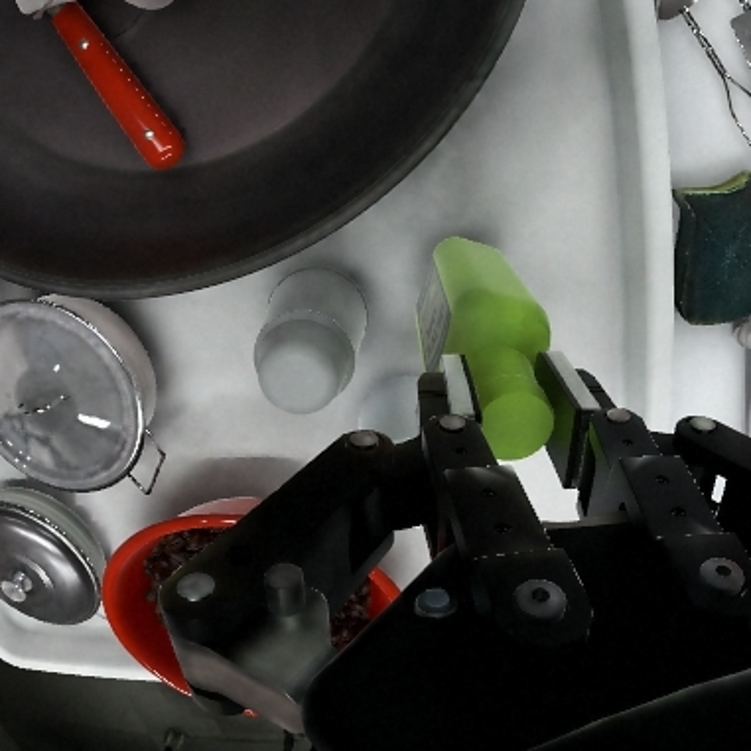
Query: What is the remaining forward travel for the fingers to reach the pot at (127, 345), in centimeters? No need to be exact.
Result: 9cm
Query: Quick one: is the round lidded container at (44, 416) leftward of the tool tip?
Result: Yep
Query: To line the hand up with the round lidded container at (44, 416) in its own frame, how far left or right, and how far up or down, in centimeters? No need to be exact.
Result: 19cm to the left and 6cm down
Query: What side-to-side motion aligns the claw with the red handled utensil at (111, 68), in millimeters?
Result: 145mm to the left
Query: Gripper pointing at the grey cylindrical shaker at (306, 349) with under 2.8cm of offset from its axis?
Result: Nope
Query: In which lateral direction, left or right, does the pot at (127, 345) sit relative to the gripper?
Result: Left
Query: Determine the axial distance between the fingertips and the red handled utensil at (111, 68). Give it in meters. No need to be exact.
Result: 0.09m
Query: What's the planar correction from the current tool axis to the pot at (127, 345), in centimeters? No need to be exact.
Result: 15cm to the left and 3cm down
